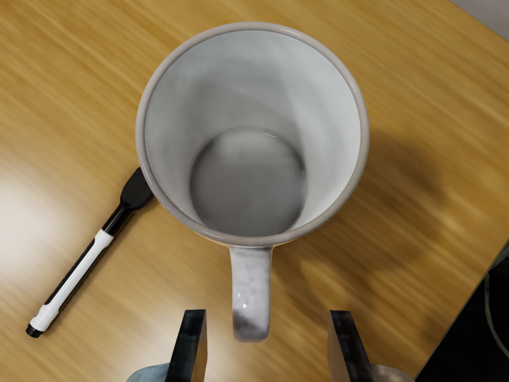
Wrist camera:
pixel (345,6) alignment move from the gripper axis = 6.1 centimeters right and 12.8 centimeters up
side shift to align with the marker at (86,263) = 10.8 centimeters left
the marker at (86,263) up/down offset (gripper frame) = 2.7 centimeters down
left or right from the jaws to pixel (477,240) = right
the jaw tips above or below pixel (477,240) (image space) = below
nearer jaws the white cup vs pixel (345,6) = the white cup
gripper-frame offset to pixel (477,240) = 14.1 centimeters right, 2.1 centimeters down and 12.2 centimeters forward
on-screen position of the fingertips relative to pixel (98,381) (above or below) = above
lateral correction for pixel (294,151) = right
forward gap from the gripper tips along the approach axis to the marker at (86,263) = 10.2 centimeters
